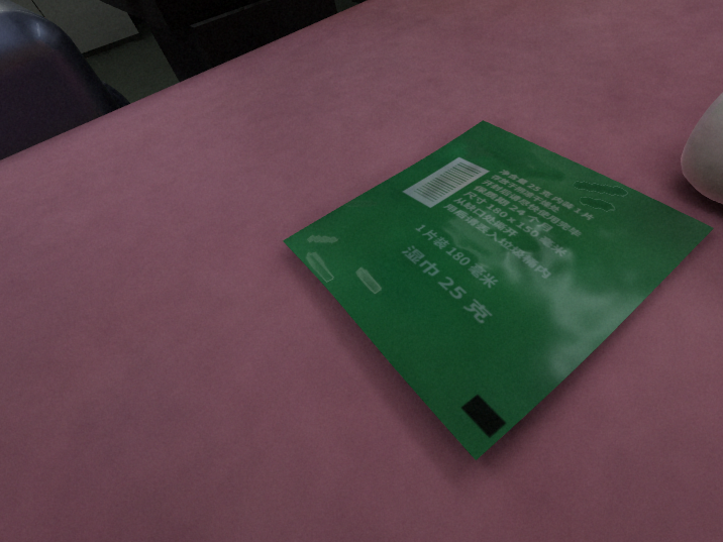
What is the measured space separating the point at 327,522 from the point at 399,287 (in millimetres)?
55

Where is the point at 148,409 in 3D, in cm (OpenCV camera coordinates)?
(-5.1, 3.4, 10.5)

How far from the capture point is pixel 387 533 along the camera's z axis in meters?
0.074

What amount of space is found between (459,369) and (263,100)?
0.609ft

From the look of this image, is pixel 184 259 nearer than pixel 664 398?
No

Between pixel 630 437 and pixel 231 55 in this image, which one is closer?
pixel 630 437

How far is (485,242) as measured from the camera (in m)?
0.107

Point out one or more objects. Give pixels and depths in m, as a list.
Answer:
- green flat packet (490, 259): 0.103 m

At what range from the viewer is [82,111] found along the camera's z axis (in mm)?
358

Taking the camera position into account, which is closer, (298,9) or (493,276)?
(493,276)

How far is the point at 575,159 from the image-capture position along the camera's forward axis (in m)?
0.131

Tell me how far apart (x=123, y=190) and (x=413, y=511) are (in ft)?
0.557

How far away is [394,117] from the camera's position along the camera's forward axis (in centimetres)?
17.6

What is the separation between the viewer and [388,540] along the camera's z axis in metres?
0.073

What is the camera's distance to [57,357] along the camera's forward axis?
4.86 inches

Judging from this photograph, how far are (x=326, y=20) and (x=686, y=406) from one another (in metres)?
0.315

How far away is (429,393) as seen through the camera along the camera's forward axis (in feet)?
0.275

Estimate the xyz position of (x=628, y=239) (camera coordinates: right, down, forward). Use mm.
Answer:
(78, -9, 101)
